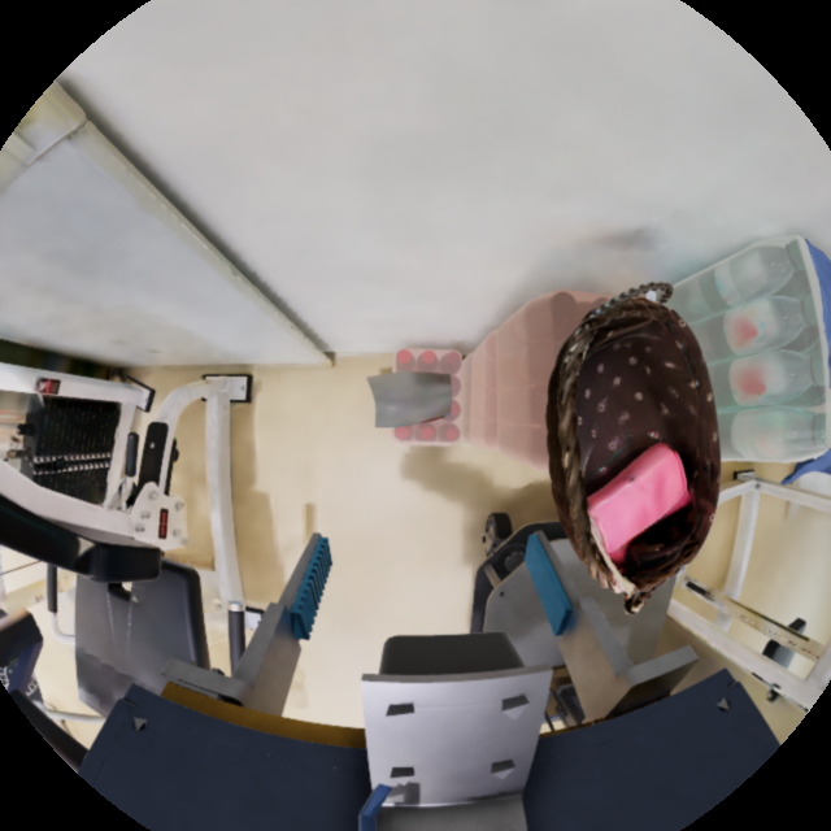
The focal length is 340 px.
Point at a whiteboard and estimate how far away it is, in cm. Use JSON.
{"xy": [153, 268], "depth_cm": 33.5}
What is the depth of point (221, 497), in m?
0.932
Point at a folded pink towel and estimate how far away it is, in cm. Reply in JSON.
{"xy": [662, 469], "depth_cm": 31.1}
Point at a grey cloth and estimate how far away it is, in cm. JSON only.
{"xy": [434, 394], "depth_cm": 81.2}
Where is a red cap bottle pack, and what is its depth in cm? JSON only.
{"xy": [429, 362], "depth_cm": 81.8}
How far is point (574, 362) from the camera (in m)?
0.260
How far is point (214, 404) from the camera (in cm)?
92.2
